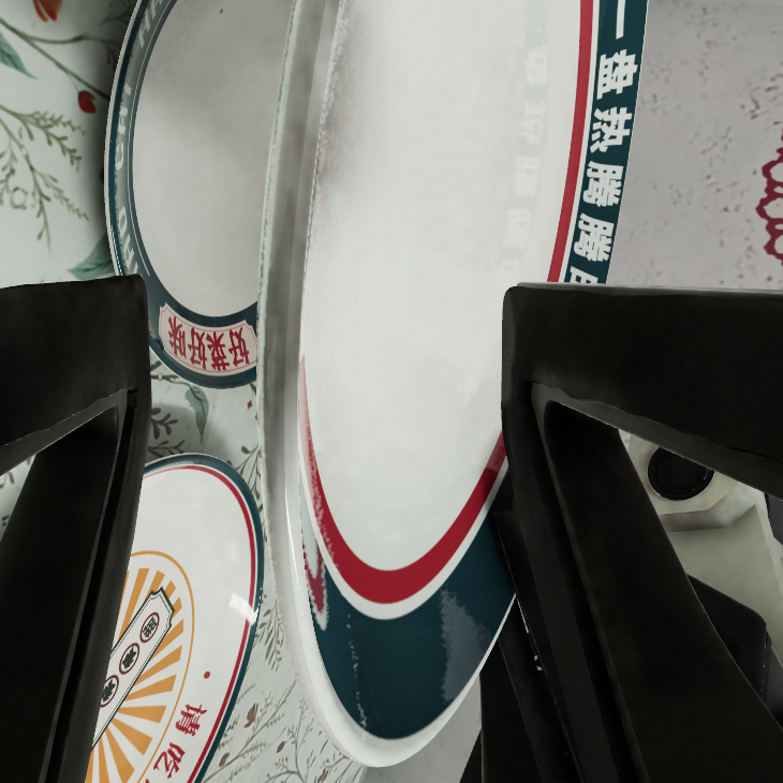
Distance from the end of the fingers to the spot at (580, 181), please.
1) 14 centimetres
2) 7 centimetres
3) 3 centimetres

1) 14 centimetres

Which side of the fingers is the spot at (221, 683) on, and how far over?
1) 3 centimetres left
2) 3 centimetres right

1) 3 centimetres left

how far in front of the tool tip is the spot at (221, 683), along the approach
1) 19 centimetres
2) 9 centimetres

1) 19 centimetres

How far are the tips of the gripper jaws from the spot at (741, 646)?
1) 31 centimetres
2) 9 centimetres
3) 16 centimetres
4) 5 centimetres

3) 16 centimetres

Vertically, in the gripper's view, how far is the spot at (221, 683) from the jaws' center line?
1) 26 centimetres up
2) 26 centimetres down

2) 26 centimetres down

